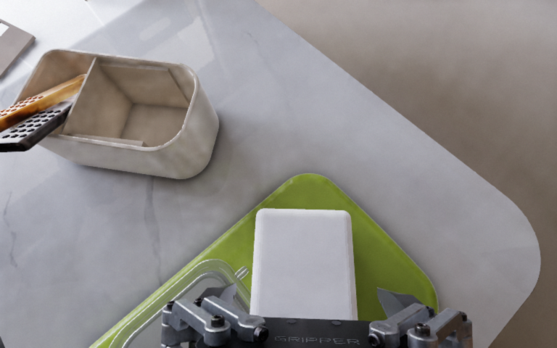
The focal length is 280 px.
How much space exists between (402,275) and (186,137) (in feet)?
0.94

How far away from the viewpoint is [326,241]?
248 millimetres

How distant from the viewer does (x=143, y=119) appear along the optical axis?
0.43m

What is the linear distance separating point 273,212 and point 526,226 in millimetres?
322

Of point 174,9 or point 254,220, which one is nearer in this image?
point 254,220

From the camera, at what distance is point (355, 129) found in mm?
406

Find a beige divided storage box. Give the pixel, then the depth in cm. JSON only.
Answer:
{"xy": [170, 123], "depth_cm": 42.3}

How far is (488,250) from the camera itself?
0.34 metres

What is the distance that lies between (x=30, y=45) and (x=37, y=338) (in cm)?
49.2

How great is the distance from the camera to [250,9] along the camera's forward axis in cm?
50.3

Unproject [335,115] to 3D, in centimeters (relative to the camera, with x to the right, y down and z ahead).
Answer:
(8.5, -8.7, 41.6)

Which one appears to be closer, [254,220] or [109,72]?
[254,220]

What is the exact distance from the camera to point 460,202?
359 mm

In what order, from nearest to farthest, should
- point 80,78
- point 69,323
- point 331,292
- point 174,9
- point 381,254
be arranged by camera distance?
point 331,292 → point 381,254 → point 69,323 → point 80,78 → point 174,9

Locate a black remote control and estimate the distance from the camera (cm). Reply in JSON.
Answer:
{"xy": [35, 125], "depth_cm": 29.9}

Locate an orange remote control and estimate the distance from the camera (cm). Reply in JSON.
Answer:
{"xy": [58, 93], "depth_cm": 34.5}

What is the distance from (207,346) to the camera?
105 millimetres

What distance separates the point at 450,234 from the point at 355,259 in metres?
0.13

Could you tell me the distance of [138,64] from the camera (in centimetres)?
35.9

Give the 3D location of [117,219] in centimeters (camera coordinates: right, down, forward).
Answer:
(-21.9, 6.2, 38.1)
